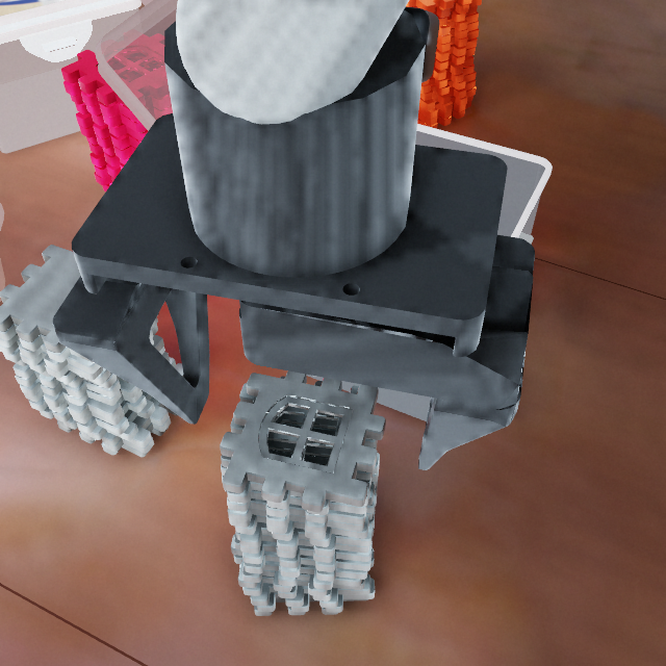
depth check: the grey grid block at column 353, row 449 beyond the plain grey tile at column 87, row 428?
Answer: no
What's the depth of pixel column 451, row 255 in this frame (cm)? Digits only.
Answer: 19.3
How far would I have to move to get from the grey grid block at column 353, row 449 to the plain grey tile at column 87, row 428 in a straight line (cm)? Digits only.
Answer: 14.6
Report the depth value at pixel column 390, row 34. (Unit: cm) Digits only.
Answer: 17.5
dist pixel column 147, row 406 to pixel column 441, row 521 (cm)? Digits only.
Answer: 14.7
